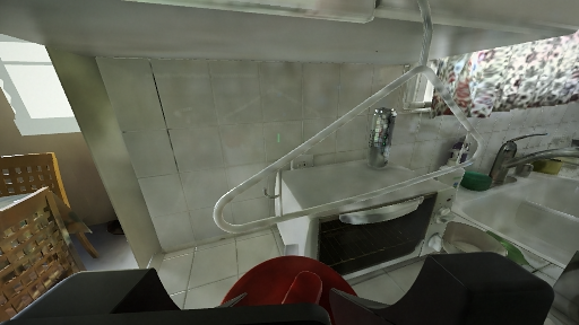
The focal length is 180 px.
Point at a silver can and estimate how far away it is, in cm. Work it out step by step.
Location: (386, 116)
Edge pixels: (376, 168), (385, 107)
Apparent span = sqrt((385 - 376)^2 + (168 - 107)^2) = 62 px
True span ≈ 16.5 cm
Distance = focal length * true span / apparent span = 180 * 16.5 / 62 = 47.9 cm
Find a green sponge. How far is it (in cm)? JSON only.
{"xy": [477, 183], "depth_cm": 75.3}
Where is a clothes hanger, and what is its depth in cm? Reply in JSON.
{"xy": [423, 67], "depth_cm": 18.0}
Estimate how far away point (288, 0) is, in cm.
15.0
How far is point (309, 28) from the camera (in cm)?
23.0
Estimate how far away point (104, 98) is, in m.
0.369
